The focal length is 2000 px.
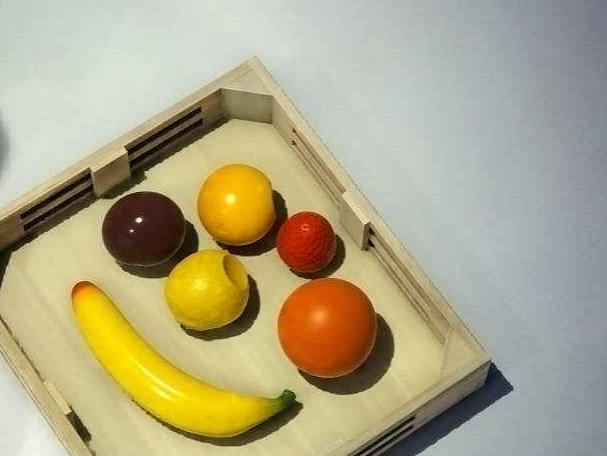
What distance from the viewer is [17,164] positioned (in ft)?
5.062

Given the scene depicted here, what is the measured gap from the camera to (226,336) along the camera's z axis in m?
1.481

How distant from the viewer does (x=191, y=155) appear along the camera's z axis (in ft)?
5.062

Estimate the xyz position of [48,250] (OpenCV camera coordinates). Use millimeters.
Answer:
(-192, 17, 1508)

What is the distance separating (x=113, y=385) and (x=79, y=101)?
240 mm

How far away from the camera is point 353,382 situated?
1.468 meters

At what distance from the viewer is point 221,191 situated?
1.475 m

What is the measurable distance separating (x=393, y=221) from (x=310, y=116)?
110 millimetres

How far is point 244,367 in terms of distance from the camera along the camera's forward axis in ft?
4.827

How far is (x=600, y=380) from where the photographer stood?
4.849 feet

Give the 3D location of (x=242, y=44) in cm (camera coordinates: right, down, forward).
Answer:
(-4.9, -14.5, 159.0)

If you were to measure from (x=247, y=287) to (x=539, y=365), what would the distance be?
0.735 feet

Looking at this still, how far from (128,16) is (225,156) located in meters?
0.150

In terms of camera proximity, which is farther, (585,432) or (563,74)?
(563,74)

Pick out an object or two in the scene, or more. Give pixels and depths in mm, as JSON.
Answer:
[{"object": "yellow lemon", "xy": [205, 296], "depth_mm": 1441}, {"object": "dark purple plum", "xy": [154, 239], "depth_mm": 1462}, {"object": "red strawberry", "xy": [299, 232], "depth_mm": 1468}, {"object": "yellow orange peach", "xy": [248, 219], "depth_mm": 1473}, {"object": "yellow banana", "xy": [193, 408], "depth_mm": 1421}, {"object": "orange fruit", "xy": [338, 342], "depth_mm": 1414}]

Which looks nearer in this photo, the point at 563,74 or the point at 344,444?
the point at 344,444

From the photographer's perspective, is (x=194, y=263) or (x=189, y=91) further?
(x=189, y=91)

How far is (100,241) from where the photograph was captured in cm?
151.2
